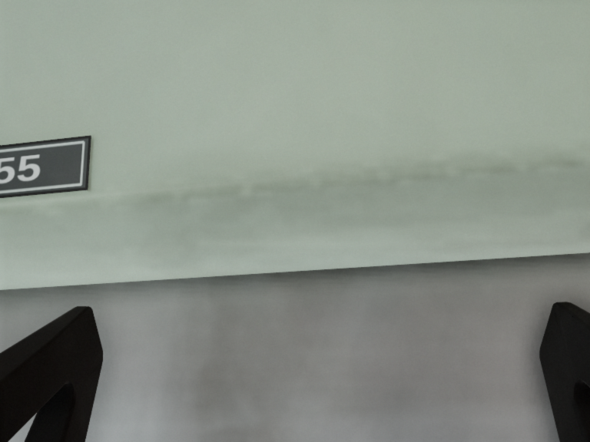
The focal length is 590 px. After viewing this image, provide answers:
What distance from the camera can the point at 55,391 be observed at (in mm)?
99

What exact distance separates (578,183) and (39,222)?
0.307 feet

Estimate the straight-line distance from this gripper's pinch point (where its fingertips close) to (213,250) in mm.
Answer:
27

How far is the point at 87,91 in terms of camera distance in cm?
10.6

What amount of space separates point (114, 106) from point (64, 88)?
0.037 feet

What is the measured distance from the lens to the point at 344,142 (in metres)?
0.094

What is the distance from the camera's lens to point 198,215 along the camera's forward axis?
10.5 cm

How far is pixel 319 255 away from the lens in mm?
124

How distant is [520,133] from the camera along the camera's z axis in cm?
8.9

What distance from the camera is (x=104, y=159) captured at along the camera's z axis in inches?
4.00

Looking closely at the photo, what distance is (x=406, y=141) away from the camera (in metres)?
0.092

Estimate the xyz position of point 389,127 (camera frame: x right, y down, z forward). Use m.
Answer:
(0.015, -0.015, 0.093)

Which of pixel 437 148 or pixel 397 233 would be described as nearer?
pixel 437 148

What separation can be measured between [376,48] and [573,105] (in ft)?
0.104

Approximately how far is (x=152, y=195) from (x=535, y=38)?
0.067 meters

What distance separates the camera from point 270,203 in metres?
0.101

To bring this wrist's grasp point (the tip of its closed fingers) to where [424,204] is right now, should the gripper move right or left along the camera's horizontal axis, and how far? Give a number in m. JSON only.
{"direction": "right", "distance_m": 0.018}

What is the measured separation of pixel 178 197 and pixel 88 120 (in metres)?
0.022

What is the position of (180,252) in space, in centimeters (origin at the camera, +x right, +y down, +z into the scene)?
(-2.4, 0.6, 12.1)

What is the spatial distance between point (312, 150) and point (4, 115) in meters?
0.058

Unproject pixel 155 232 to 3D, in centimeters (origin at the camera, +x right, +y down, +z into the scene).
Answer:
(-2.6, 0.2, 11.2)

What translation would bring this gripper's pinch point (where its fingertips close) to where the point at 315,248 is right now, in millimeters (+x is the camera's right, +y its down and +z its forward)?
(0, -16, 2)
